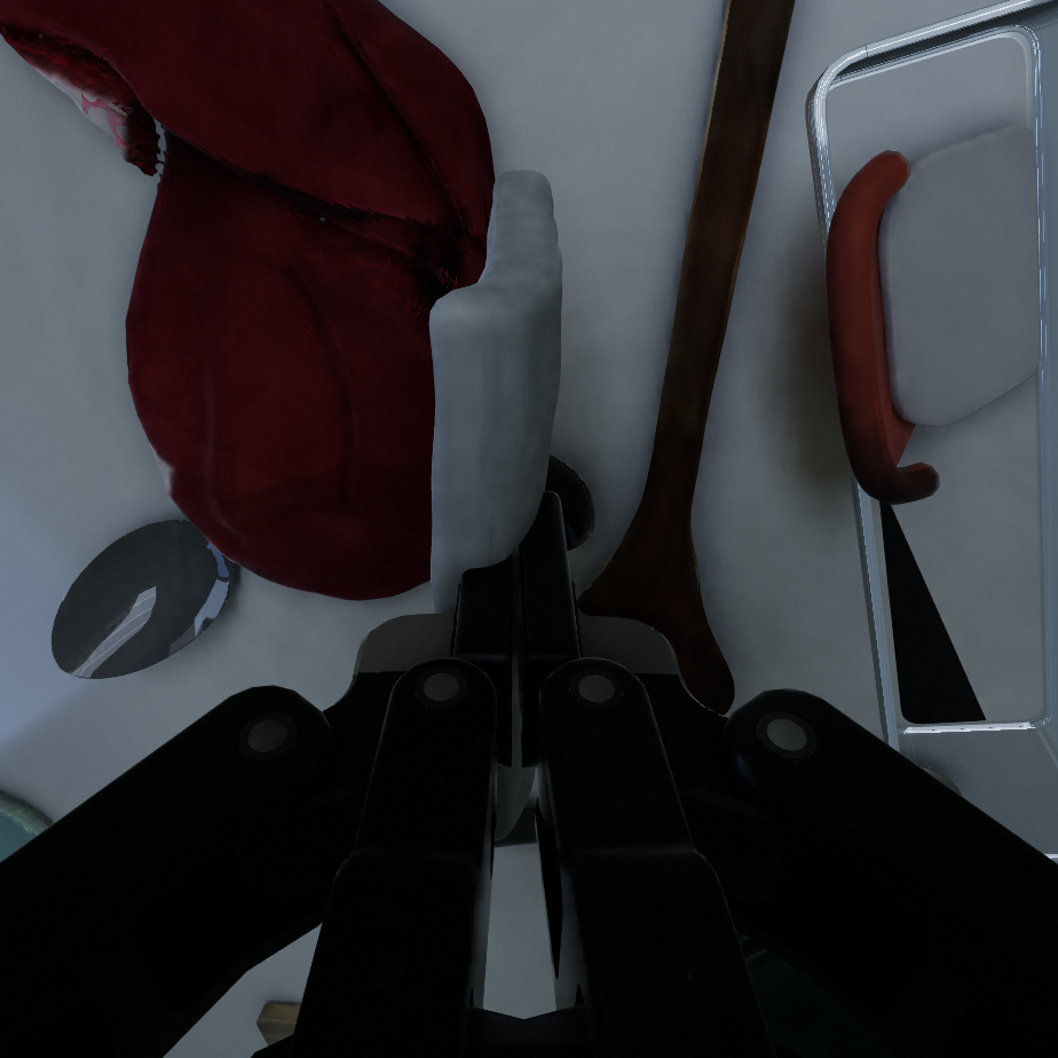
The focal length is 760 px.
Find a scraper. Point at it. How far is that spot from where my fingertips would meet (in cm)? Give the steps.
Where the fingertips would meet: pixel (514, 535), depth ~ 12.7 cm
Scraper: pixel (978, 202), depth ~ 18.3 cm
Forward = object depth - fingertip depth = 18.3 - 12.7 = 5.6 cm
Right of the fingertips ~ 11.3 cm
Down from the fingertips ~ -7.6 cm
Total distance = sqrt(forward**2 + right**2 + down**2) = sqrt(5.6**2 + 11.3**2 + (-7.6)**2) = 14.7 cm
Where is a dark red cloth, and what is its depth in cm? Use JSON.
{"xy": [212, 50], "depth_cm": 21.3}
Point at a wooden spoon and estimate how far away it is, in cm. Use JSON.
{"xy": [753, 39], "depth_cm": 18.7}
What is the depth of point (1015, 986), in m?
0.06
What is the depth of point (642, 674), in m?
0.09
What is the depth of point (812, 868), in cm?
8.9
